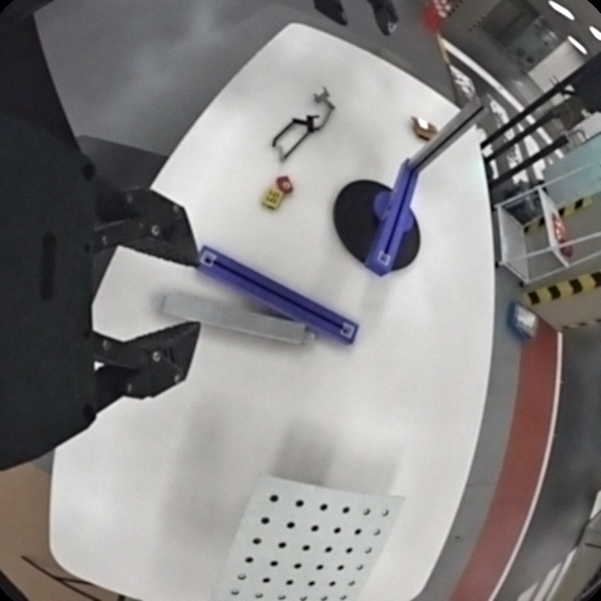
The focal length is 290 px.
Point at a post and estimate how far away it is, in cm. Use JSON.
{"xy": [211, 314], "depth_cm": 28.7}
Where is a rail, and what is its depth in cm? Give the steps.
Location: (226, 267)
Endpoints: (270, 308), (282, 284)
Span in pixels = √((282 - 270)² + (308 - 284)²) = 27 px
Real span ≈ 3.0 cm
Depth = focal length · real span / span in pixels = 290 · 3.0 / 27 = 32.2 cm
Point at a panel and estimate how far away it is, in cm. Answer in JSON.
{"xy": [274, 586], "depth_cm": 18.2}
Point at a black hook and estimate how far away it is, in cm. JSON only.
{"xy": [309, 121], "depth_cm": 38.6}
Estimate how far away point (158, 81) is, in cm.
120.7
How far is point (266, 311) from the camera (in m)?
0.327
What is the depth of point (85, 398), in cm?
6.2
